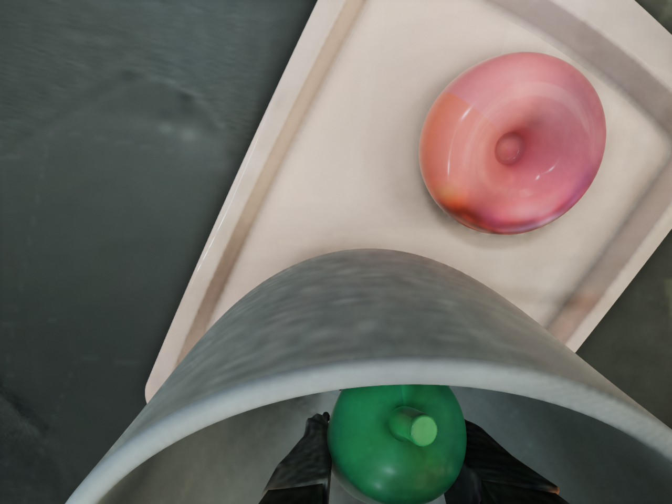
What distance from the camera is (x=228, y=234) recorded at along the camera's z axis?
0.491 feet

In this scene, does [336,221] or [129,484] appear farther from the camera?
[336,221]

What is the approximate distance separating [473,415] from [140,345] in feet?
0.47

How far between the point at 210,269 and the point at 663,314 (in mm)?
191

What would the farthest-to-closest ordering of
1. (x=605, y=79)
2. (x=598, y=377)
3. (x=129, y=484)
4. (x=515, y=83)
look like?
(x=605, y=79) > (x=515, y=83) > (x=129, y=484) > (x=598, y=377)

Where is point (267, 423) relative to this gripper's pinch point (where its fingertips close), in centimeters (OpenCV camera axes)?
(-3.9, 2.4, 5.5)

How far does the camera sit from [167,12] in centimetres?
13.9

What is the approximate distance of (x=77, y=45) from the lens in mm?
142

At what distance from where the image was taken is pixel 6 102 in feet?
0.48

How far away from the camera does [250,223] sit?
0.517ft

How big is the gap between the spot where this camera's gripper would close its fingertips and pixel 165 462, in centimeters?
5.8

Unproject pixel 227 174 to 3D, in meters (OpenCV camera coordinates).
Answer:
(-0.042, -0.030, 0.156)

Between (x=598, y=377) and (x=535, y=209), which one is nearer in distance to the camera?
(x=598, y=377)

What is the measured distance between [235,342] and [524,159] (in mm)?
112

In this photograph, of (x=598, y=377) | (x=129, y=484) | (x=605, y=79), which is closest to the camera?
(x=598, y=377)

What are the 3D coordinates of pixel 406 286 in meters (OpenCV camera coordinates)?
(0.014, 0.007, 0.081)

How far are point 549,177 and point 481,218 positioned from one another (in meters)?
0.02

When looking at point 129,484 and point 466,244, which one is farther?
point 466,244

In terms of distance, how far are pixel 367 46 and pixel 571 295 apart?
128 millimetres

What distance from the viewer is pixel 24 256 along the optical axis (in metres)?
0.17

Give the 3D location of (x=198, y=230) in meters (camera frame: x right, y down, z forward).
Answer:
(-0.055, -0.009, 0.162)

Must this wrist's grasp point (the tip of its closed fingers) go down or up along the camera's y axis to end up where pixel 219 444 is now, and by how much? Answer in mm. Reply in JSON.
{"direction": "down", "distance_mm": 21}

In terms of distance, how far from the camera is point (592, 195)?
0.511 ft

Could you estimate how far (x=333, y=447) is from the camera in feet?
0.27

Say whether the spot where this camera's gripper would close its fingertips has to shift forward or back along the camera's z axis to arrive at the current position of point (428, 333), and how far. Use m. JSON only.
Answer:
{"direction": "back", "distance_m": 0.049}

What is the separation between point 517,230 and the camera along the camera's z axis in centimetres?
13.5

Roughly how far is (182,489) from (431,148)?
0.13 meters
